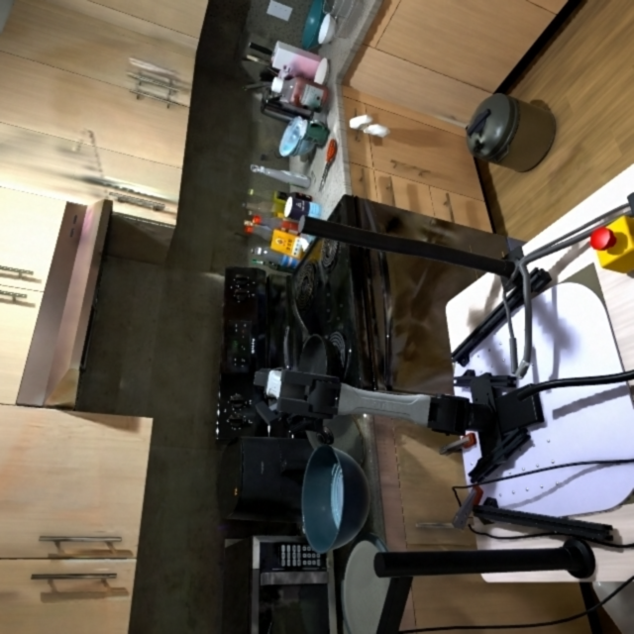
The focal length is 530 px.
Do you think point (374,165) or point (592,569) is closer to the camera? point (592,569)
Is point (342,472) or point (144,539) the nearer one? point (342,472)
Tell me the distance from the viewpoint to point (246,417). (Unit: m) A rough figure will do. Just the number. 2.0
